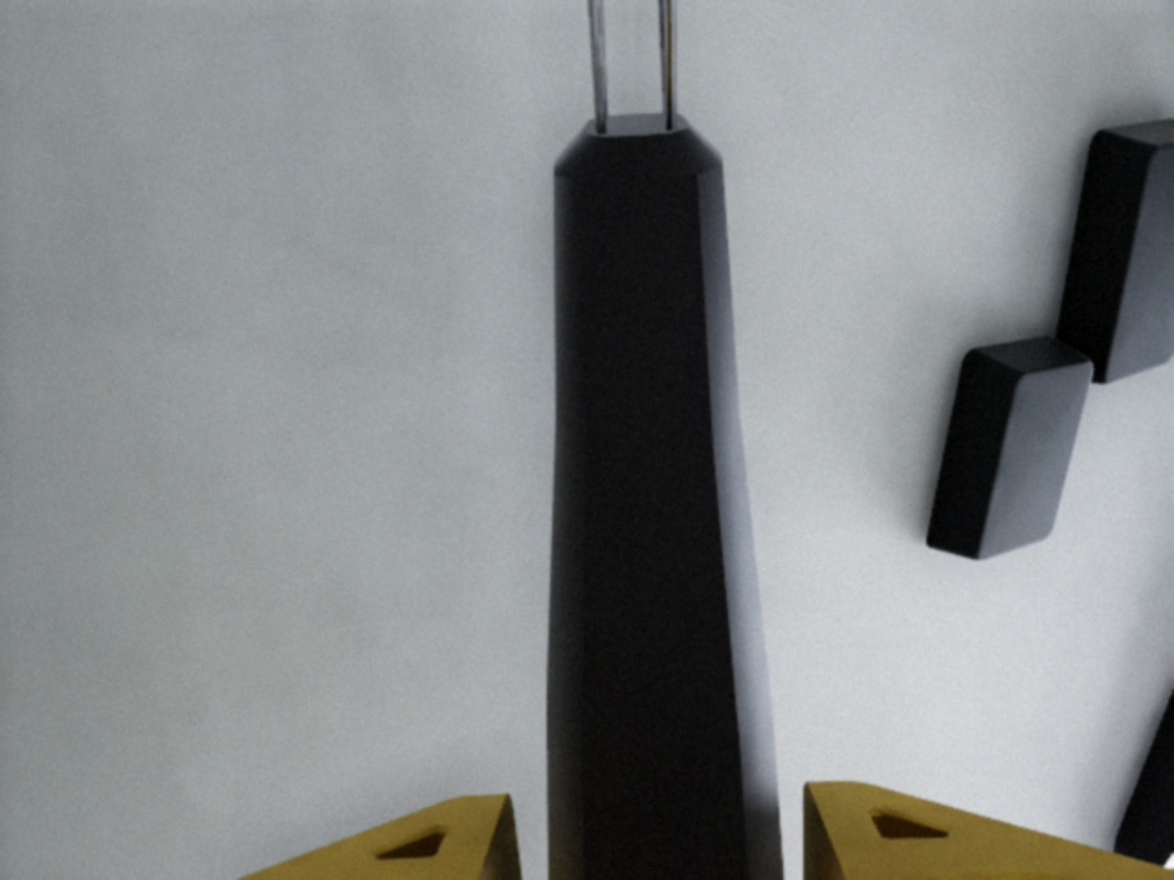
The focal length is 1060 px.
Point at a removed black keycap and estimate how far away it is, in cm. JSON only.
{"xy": [1000, 473], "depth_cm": 12.9}
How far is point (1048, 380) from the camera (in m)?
0.127
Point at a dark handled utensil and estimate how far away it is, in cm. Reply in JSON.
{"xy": [650, 589], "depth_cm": 6.5}
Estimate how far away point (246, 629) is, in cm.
8.9
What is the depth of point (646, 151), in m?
0.058
